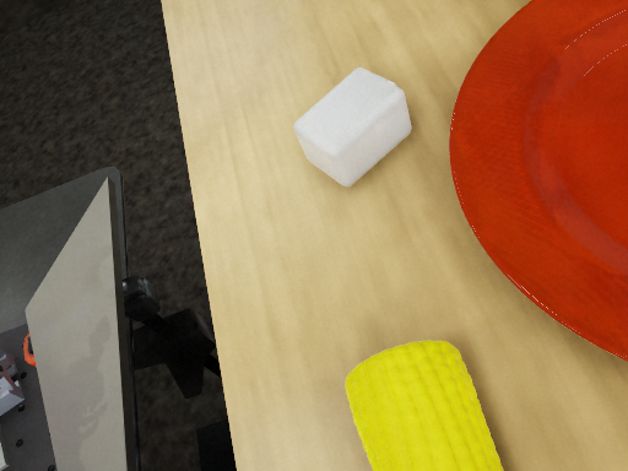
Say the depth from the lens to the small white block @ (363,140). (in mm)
312 mm
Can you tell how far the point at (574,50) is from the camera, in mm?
319 mm
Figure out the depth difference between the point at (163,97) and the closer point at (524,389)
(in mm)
1453 mm
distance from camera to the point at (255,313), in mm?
309 mm
